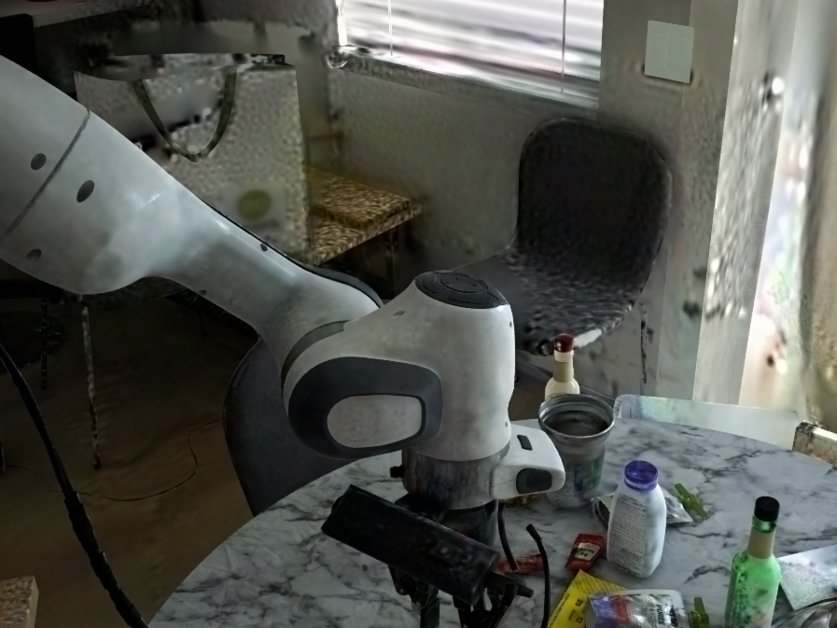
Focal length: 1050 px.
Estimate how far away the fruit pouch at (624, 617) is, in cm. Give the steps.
True size ≈ 11.4 cm
Opposite edges: (584, 617), (689, 617)
Apparent size = 689 − 584 = 105 px
Depth = focal length × true size ÷ apparent size = 1050 × 11.4 ÷ 105 = 114.0 cm
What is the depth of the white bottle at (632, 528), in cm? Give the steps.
True size ≈ 6.5 cm
Opposite edges: (608, 525), (665, 533)
Apparent size = √((665 − 608)² + (533 − 525)²) = 58 px
Depth = focal length × true size ÷ apparent size = 1050 × 6.5 ÷ 58 = 117.7 cm
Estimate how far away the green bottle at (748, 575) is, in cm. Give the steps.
True size ≈ 4.9 cm
Opposite edges: (730, 572), (778, 581)
Apparent size = √((778 − 730)² + (581 − 572)²) = 49 px
Depth = focal length × true size ÷ apparent size = 1050 × 4.9 ÷ 49 = 105.0 cm
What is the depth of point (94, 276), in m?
0.662
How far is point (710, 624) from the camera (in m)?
1.151
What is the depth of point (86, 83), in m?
2.298
